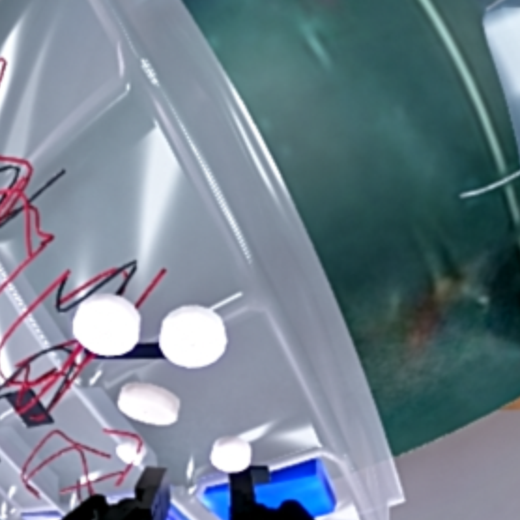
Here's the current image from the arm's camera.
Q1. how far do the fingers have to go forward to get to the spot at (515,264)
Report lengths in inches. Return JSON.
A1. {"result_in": 0.6}

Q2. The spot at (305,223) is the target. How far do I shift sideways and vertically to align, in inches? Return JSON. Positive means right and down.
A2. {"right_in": 1.7, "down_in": -3.9}

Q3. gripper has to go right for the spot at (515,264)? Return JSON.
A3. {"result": true}

